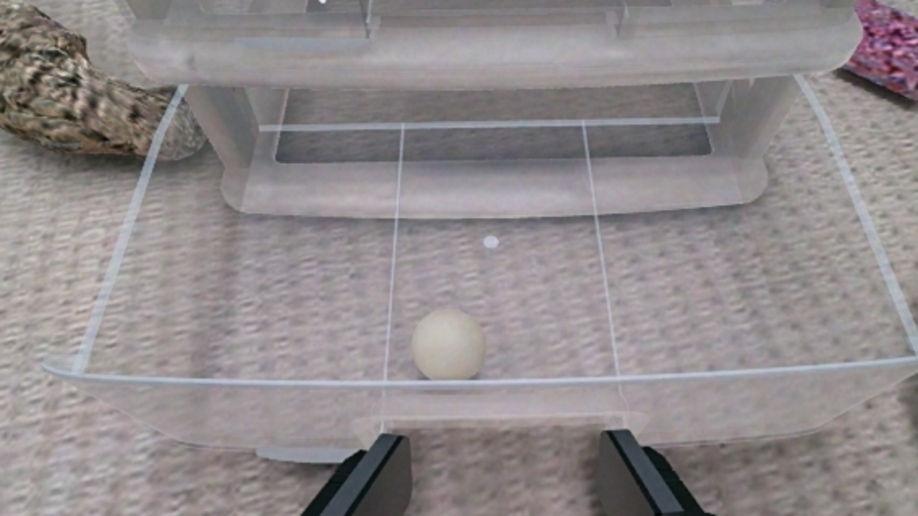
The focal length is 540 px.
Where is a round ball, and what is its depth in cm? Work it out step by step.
Location: (459, 343)
Endpoints: (411, 344), (485, 344)
Size in pixels = 485 - 411 = 74 px
True size: about 2.2 cm
Depth = focal length * true size / size in pixels = 540 * 2.2 / 74 = 16.1 cm
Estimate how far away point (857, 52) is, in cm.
25.2
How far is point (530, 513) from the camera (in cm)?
16.4
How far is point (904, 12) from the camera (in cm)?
27.4
